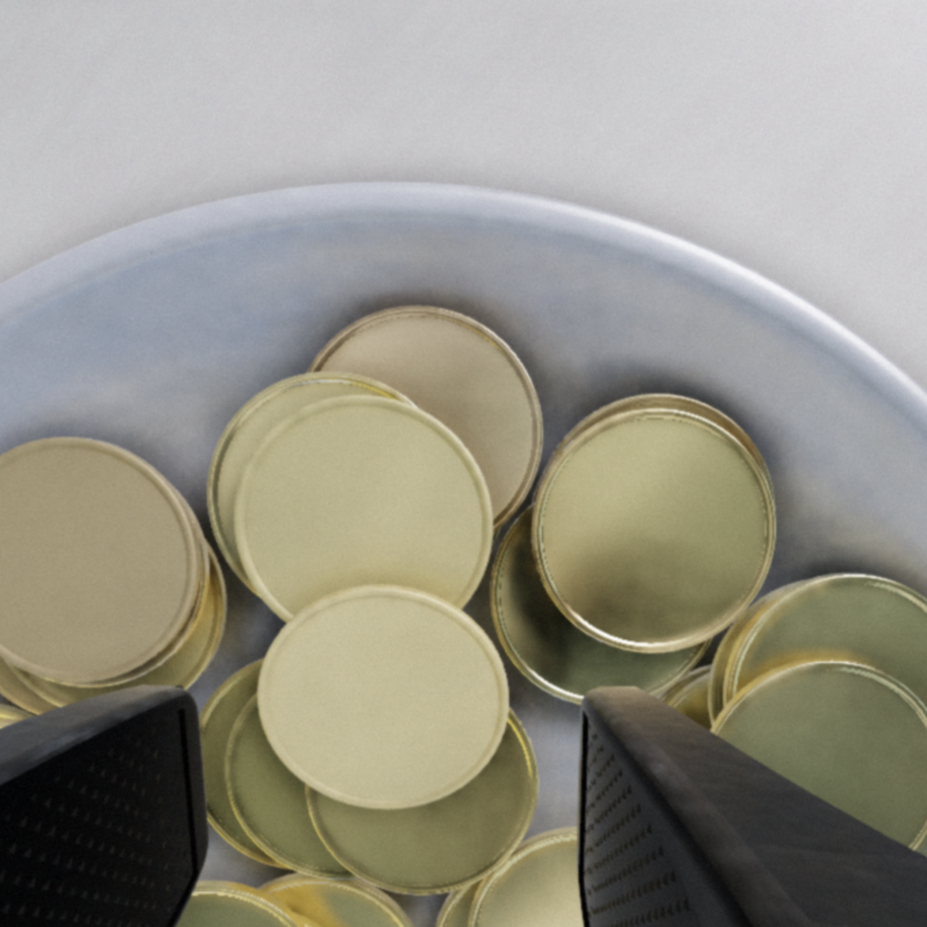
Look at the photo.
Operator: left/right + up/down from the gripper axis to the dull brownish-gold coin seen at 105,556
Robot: 4.2 cm left, then 1.8 cm up.
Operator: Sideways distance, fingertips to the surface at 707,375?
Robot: 4.1 cm right.
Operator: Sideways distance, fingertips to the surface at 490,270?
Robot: 1.1 cm right.
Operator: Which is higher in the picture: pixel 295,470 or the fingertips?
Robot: Pixel 295,470.
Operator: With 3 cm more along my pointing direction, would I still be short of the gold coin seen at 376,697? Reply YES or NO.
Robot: NO.
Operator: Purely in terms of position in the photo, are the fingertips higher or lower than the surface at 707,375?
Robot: Lower.
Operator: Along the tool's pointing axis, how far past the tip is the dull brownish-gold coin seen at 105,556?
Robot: 2.2 cm.
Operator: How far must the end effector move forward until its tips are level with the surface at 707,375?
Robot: 2.7 cm.
